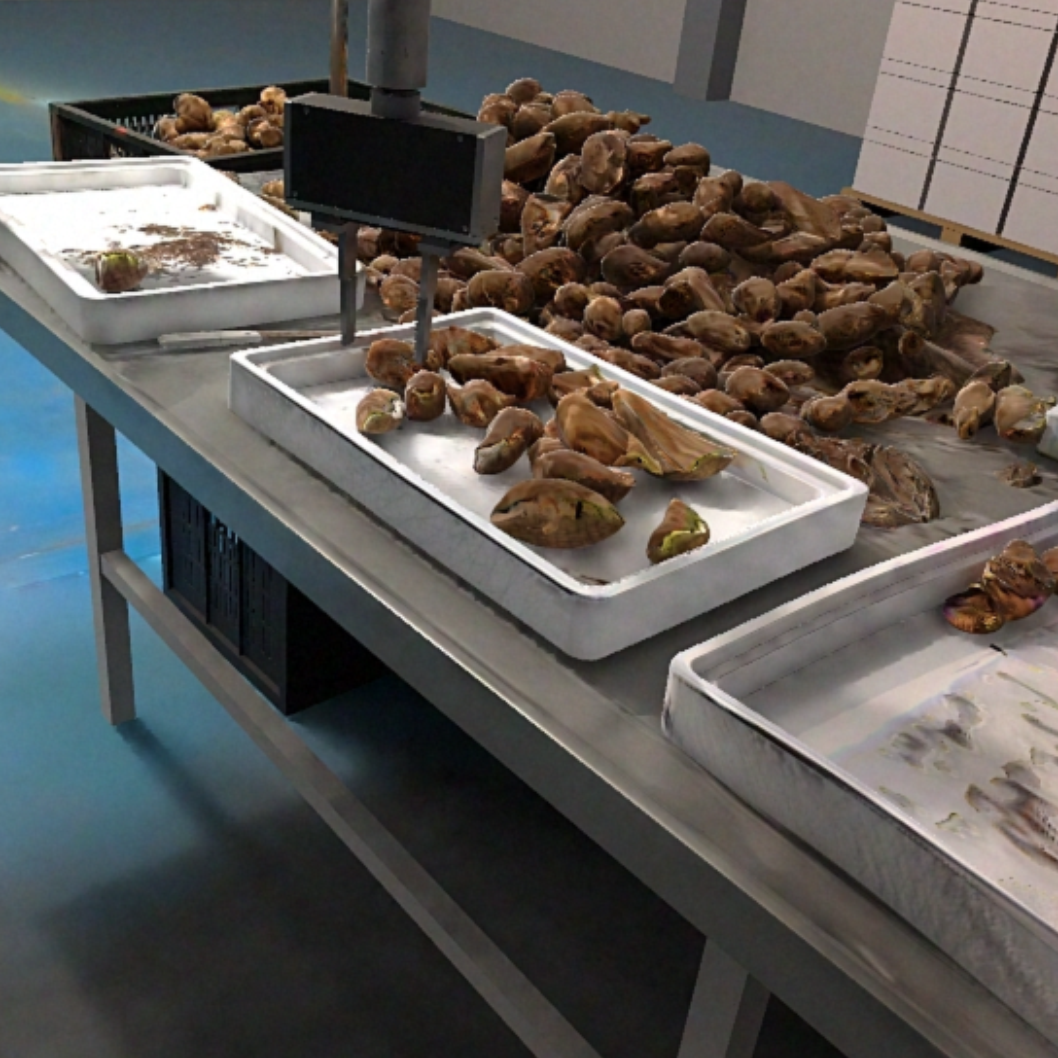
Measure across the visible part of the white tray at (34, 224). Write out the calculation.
Real span ≈ 34.6 cm
Edges: (0, 256), (328, 241)
Span in the image = √((328 - 0)² + (256 - 241)²) = 328 px
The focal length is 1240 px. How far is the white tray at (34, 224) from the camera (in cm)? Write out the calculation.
Distance = focal length × real span / span in the image = 1240 × 34.6 / 328 = 130.8 cm
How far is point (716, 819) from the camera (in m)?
0.67
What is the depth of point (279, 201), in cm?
152.2
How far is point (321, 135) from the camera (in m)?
0.90
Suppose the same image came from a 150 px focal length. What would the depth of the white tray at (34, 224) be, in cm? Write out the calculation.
Distance = focal length × real span / span in the image = 150 × 34.6 / 328 = 15.8 cm
